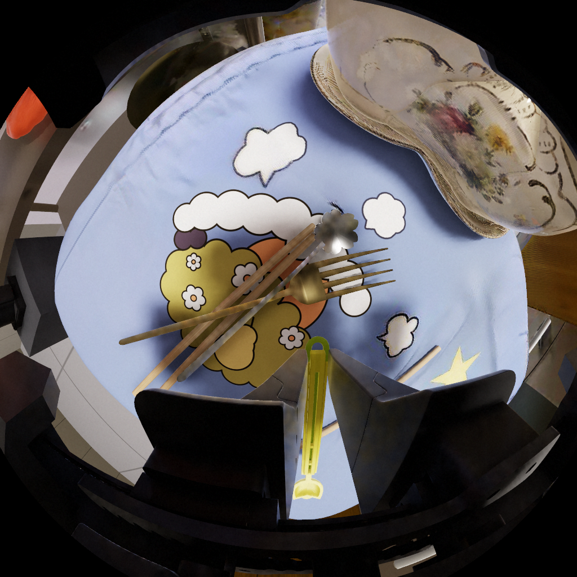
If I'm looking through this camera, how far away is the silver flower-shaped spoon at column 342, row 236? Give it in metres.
0.14 metres
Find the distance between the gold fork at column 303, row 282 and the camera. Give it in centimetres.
14 centimetres
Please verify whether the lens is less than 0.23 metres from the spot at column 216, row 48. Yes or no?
No
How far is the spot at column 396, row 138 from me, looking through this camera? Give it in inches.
4 inches
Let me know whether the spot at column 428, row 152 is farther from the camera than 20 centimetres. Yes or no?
No
